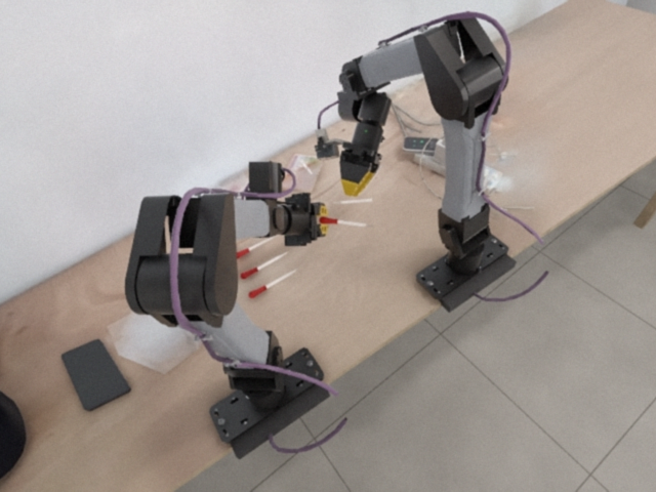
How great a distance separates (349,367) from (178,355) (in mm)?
333

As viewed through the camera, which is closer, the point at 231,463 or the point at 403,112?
the point at 403,112

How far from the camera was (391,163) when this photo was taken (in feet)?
3.516

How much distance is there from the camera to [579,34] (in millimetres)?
1381

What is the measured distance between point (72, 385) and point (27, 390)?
9.1 cm

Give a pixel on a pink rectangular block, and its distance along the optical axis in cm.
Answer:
(306,159), 110.5 cm

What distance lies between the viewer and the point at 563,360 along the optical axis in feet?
4.694

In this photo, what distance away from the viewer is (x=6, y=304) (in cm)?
91.3

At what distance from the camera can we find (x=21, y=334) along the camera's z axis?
858mm

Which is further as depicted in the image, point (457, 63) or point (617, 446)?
point (617, 446)

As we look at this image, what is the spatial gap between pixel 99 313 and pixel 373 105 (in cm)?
72.3

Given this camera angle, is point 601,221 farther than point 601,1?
Yes

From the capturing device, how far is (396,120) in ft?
3.899

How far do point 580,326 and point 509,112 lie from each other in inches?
34.40

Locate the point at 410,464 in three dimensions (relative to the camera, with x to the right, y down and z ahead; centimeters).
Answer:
(26.2, 69.5, 127.8)

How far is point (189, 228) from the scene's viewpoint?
436mm

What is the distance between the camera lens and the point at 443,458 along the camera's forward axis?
1.279 metres

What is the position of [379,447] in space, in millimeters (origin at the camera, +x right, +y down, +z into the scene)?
(169, 660, 1319)
